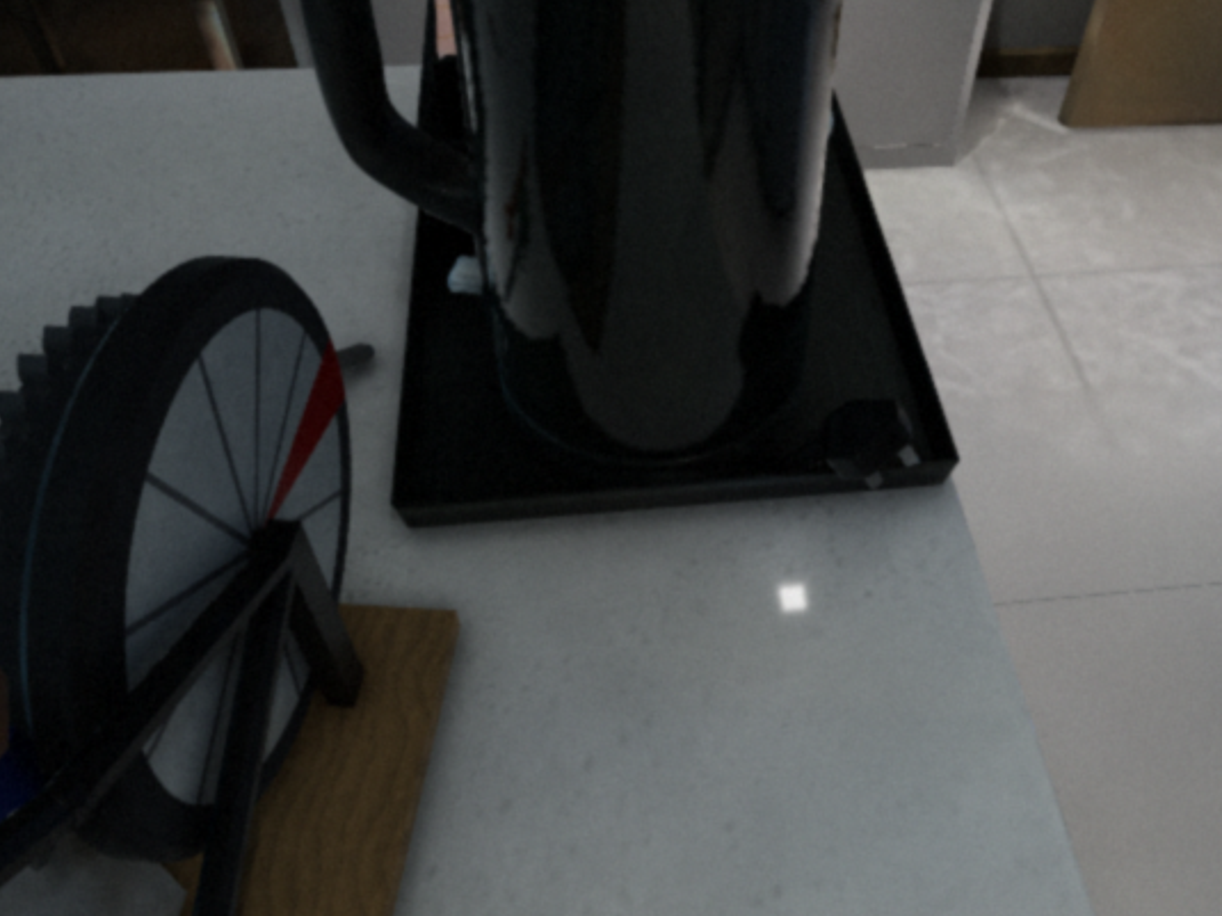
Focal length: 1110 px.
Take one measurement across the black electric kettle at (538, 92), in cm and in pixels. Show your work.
True size ≈ 19.3 cm
Endpoints: (308, 45), (826, 152)
Size in the image = sqrt((826 - 308)^2 + (152 - 45)^2) = 529 px
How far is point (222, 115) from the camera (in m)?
0.658
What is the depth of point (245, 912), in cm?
35.2
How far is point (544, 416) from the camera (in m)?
0.467
